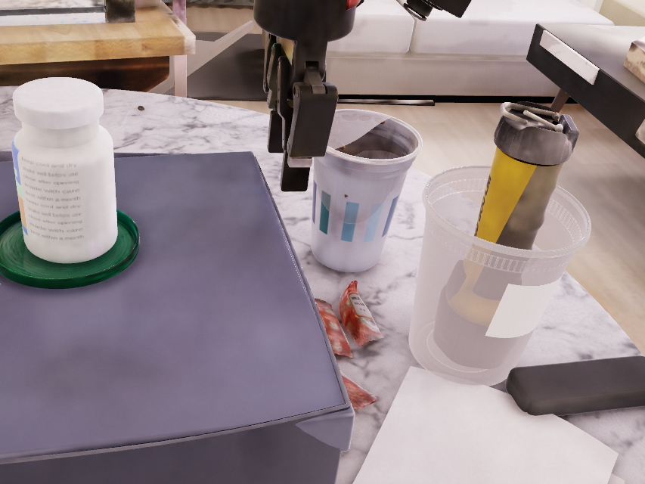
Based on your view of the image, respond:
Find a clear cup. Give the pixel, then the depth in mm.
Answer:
(463,340), 523 mm

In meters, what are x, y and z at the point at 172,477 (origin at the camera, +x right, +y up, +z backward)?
(-0.073, -0.114, -0.345)

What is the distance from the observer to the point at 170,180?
51.8cm

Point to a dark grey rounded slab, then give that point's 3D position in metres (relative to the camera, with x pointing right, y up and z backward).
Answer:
[548, 383], at (0.168, -0.105, -0.538)

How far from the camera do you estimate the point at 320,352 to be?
39.1 centimetres

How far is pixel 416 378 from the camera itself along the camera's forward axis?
1.803 feet

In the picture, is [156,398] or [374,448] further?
[374,448]

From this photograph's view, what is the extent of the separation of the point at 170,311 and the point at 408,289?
29.3 centimetres

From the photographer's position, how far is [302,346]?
1.290 feet

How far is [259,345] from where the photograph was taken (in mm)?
389

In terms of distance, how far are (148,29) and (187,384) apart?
2.403 feet

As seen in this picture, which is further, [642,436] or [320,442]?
[642,436]

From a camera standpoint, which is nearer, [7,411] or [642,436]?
[7,411]

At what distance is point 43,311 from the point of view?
389 millimetres

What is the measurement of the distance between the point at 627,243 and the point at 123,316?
2073mm

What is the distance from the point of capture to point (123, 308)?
0.399 metres

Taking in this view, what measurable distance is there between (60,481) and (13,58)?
70.7 centimetres

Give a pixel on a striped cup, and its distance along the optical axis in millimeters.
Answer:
(327, 241), 638 millimeters

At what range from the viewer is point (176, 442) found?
33.0 cm

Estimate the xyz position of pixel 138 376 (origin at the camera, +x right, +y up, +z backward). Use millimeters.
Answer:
(-93, -68, -359)

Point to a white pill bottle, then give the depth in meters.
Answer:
[69,214], 0.401 meters
